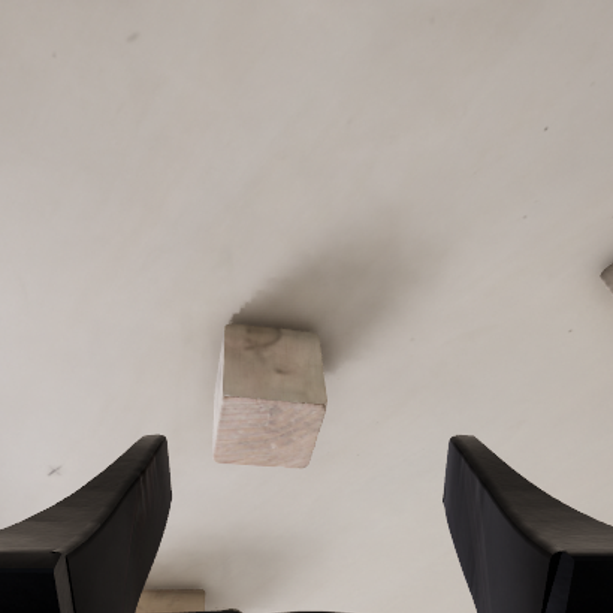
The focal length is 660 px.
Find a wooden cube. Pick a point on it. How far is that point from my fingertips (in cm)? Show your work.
Where the fingertips would meet: pixel (307, 474), depth ≈ 17.7 cm
Wooden cube: pixel (292, 390), depth ≈ 24.1 cm
Ahead = object depth − fingertip depth = 24.1 − 17.7 = 6.4 cm
Right of the fingertips ≈ -0.5 cm
Down from the fingertips ≈ -1.6 cm
Straight-line distance = √(ahead² + right² + down²) = √(6.4² + (-0.5)² + (-1.6)²) = 6.6 cm
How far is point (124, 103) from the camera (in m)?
0.205
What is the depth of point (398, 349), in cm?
28.0
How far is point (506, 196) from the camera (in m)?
0.236
